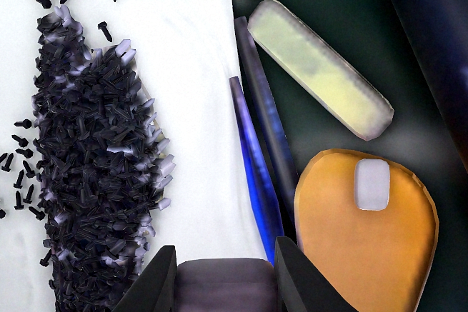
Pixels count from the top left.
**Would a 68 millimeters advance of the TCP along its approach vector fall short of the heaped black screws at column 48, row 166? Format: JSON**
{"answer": true}

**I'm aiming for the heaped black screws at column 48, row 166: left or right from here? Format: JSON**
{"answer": "left"}

